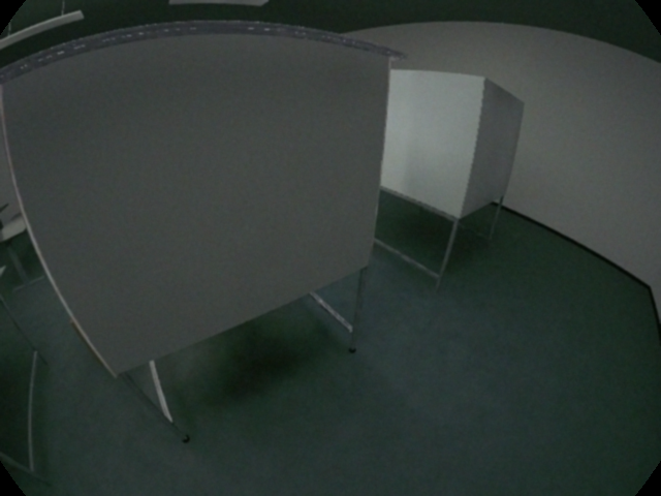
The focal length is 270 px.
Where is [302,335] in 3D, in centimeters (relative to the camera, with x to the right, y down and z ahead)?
(-20.0, 61.4, 183.3)

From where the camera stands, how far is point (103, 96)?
0.392m

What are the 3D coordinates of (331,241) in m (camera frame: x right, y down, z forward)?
(0.002, -0.027, 1.085)

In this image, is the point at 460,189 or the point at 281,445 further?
the point at 460,189

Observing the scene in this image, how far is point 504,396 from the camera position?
4.389 feet

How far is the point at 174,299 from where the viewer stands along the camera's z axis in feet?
2.439

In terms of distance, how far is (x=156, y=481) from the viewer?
81.9 cm

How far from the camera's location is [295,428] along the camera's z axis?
124.0 centimetres

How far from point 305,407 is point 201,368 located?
723 mm

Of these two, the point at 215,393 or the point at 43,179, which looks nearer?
the point at 43,179

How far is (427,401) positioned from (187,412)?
1427mm

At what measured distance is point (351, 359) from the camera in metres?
1.671

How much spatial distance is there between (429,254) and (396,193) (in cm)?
90.1

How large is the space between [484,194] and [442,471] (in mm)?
2074

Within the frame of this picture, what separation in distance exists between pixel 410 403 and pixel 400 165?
177.9 centimetres

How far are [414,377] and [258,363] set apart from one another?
100.7cm

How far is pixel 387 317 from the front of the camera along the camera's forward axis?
78.91 inches

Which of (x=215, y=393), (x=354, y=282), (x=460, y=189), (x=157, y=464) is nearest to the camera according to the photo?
(x=157, y=464)

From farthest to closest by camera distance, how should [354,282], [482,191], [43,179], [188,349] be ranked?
[354,282] → [482,191] → [188,349] → [43,179]

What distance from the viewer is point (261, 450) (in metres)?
1.108

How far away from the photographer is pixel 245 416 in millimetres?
1268

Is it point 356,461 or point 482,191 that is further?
point 482,191

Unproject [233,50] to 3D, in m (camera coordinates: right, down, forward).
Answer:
(-0.248, -0.507, 0.534)
